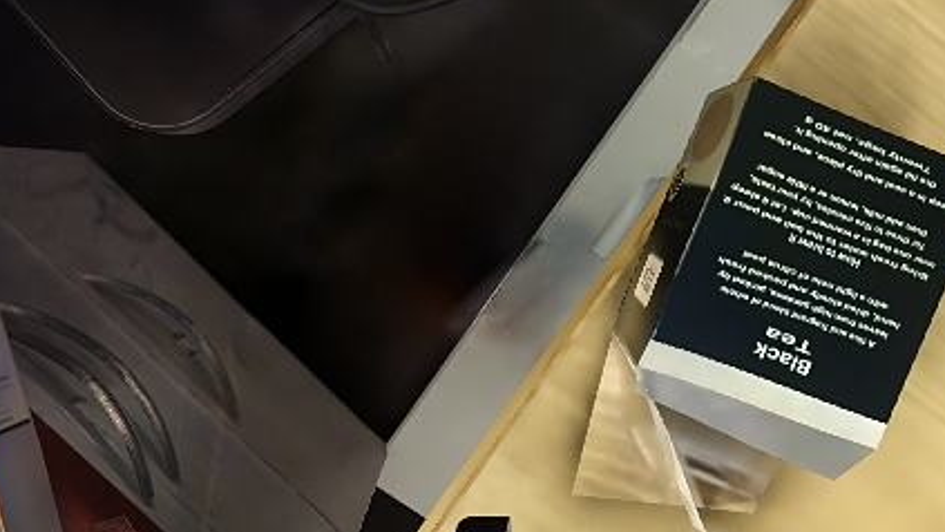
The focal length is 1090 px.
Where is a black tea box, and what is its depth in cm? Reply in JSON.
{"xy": [756, 327], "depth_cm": 28.1}
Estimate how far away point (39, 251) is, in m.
0.726
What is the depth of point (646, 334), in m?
0.281
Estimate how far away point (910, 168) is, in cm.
27.8
